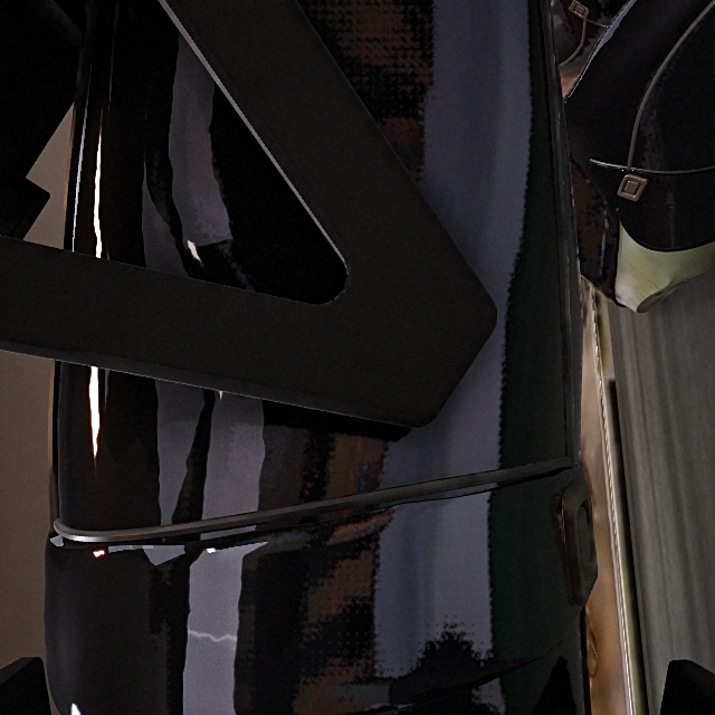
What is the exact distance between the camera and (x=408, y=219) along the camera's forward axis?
0.210ft

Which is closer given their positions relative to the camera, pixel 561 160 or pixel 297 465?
pixel 297 465

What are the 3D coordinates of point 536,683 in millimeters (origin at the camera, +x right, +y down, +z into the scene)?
(19, 35, 72)

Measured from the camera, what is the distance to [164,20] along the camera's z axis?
78 mm

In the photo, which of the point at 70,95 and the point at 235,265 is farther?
the point at 70,95

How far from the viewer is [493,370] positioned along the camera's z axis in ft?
0.258

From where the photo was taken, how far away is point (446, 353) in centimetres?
6.6

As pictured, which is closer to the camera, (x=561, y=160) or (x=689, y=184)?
(x=561, y=160)

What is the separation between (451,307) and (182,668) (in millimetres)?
41

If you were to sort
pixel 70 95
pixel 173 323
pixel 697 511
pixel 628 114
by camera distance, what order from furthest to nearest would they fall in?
pixel 697 511
pixel 628 114
pixel 70 95
pixel 173 323

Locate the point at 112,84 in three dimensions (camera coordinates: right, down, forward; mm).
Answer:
(-29, -33, 80)

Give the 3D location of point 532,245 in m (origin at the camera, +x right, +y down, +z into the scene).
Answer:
(0.023, -0.015, 0.089)

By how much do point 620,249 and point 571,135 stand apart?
0.255ft

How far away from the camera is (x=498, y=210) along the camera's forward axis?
3.41 inches

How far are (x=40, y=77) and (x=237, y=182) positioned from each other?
0.088 meters

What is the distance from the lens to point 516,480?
0.253ft

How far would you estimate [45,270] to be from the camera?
0.059 m

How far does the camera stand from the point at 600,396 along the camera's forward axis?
54.7 centimetres

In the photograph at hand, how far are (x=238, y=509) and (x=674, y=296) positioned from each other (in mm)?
444

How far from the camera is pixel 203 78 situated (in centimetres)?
7.9

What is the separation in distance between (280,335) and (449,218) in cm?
3.1

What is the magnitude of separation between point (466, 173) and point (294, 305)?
3.5cm

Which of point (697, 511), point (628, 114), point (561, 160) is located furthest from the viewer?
point (697, 511)
